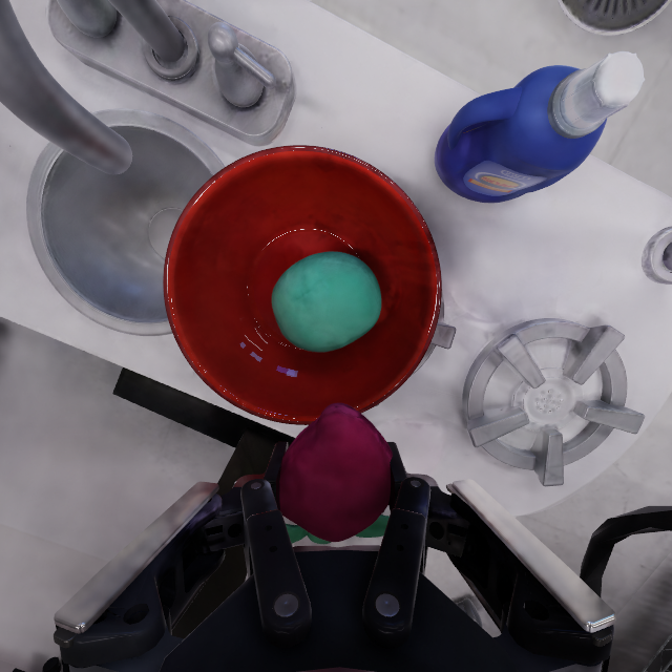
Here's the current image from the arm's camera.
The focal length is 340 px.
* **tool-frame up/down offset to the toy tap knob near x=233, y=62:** up 8.4 inches
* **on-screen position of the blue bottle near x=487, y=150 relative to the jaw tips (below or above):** above
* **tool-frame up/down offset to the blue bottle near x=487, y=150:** up 6.5 inches
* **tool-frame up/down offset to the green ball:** up 3.5 inches
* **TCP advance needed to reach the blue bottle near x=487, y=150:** 1.1 inches
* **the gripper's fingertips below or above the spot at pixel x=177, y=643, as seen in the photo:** above
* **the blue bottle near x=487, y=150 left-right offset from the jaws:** right 3.3 inches
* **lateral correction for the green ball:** left 0.3 inches
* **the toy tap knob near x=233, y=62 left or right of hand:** left
